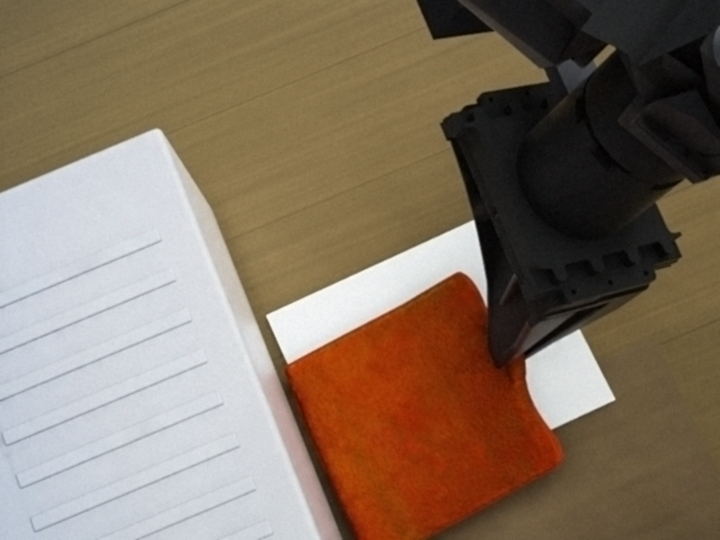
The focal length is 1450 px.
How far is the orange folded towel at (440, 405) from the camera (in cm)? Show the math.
Physical size ≈ 11.1 cm
Edges: (325, 468), (525, 359)
Size in the image = √((525 − 325)² + (468 − 359)²) = 228 px
Depth = focal length × physical size ÷ size in the image = 1450 × 11.1 ÷ 228 = 70.6 cm
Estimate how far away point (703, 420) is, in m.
0.710
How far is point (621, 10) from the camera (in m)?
0.510
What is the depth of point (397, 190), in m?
0.756
